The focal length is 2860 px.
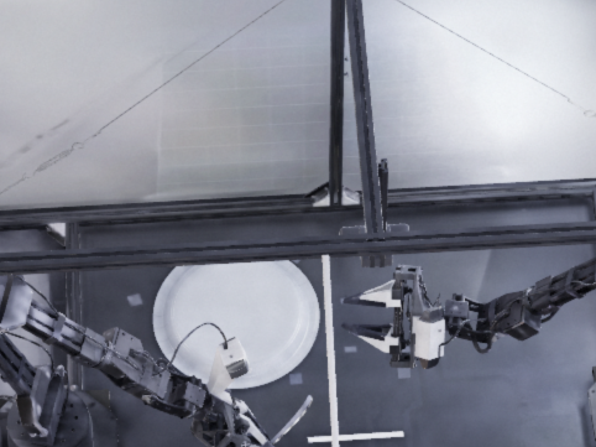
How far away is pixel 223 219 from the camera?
15.143 ft

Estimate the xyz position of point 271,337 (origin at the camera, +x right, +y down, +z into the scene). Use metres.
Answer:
(-0.041, 0.178, 4.471)

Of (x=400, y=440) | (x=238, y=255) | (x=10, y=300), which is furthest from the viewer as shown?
(x=400, y=440)

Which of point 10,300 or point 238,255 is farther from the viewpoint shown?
point 10,300

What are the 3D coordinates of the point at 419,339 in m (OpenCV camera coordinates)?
(0.177, 0.169, 4.162)

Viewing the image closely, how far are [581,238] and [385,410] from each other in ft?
3.654

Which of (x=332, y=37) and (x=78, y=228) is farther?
(x=78, y=228)

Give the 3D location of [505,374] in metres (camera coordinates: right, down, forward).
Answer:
(0.322, 0.235, 4.453)

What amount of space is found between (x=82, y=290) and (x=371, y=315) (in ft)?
1.511

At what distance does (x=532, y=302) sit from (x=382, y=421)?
375 millimetres

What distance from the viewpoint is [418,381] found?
444.7cm

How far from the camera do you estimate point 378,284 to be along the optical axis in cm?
454.6

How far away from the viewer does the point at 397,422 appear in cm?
440.7

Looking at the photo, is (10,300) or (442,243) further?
(10,300)

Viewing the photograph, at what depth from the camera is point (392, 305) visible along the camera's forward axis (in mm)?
4235

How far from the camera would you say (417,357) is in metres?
4.298

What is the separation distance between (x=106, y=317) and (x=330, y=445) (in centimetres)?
42.0

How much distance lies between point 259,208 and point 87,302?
317 mm

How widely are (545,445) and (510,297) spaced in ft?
0.990

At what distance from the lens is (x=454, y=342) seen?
4486 millimetres

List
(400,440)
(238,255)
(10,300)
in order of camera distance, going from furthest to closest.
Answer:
(400,440) > (10,300) > (238,255)

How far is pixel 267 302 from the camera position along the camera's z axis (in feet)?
14.783

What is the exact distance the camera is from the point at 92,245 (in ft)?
15.059
